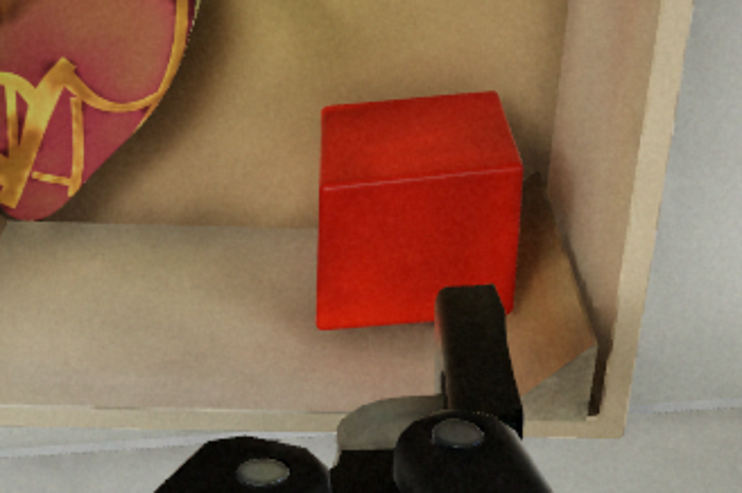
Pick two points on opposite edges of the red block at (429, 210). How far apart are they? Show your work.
Physical span ≈ 3.4 cm
Edge pixels: (319, 210), (519, 210)
Span in the image = 519 − 319 = 200 px
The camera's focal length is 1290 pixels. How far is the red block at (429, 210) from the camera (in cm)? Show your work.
Distance = focal length × physical span ÷ span in the image = 1290 × 3.4 ÷ 200 = 21.9 cm
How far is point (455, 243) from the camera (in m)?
0.220
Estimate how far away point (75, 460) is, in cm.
29.0
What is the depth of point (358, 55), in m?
0.245
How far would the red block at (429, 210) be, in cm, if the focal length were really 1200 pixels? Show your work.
Distance = focal length × physical span ÷ span in the image = 1200 × 3.4 ÷ 200 = 20.4 cm
